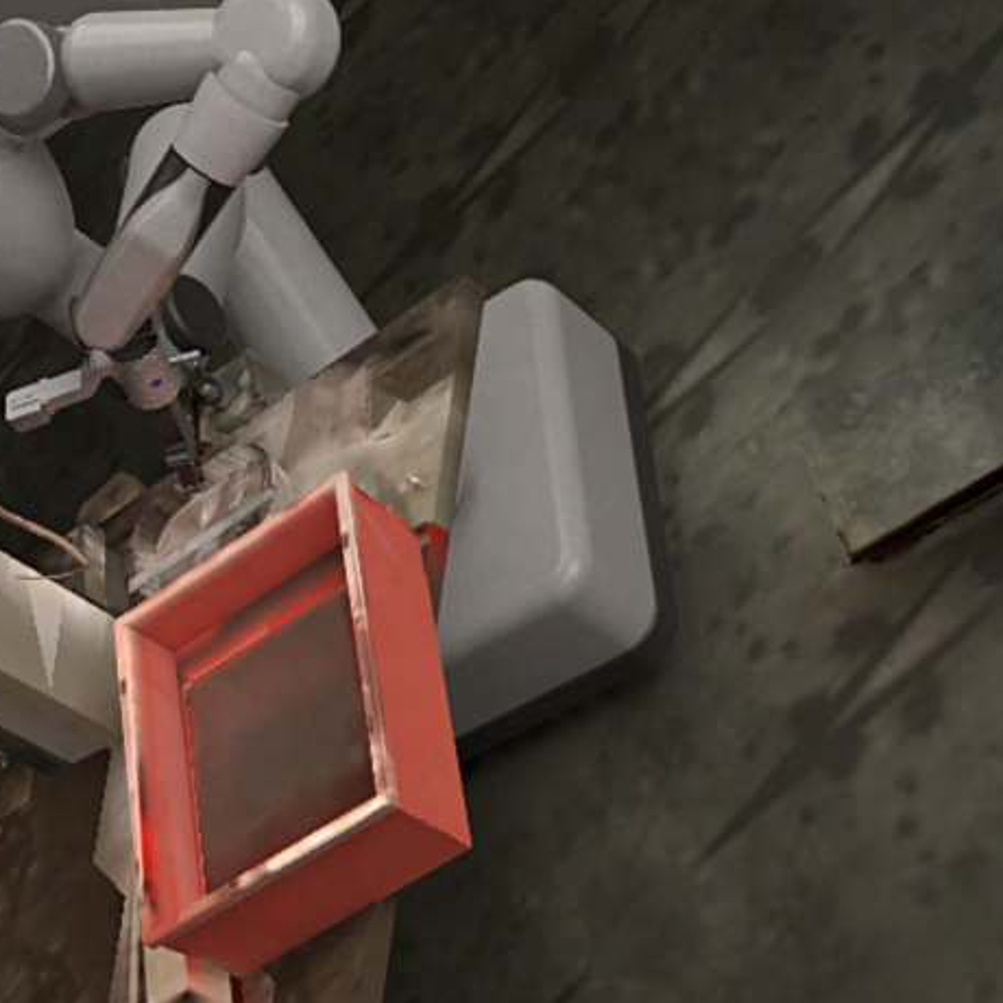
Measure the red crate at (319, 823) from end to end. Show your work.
Physical span ~ 41.7 cm
Opposite edges: (246, 534), (314, 935)
Span in the image = sqrt((314 - 246)**2 + (935 - 534)**2) = 407 px
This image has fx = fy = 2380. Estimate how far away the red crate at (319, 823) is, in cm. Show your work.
Depth = focal length * physical span / span in the image = 2380 * 41.7 / 407 = 243.8 cm
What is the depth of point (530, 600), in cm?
307.4
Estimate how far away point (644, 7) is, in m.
4.00
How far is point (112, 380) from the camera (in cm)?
288.7
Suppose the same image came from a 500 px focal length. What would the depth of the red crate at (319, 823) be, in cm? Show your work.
Depth = focal length * physical span / span in the image = 500 * 41.7 / 407 = 51.2 cm
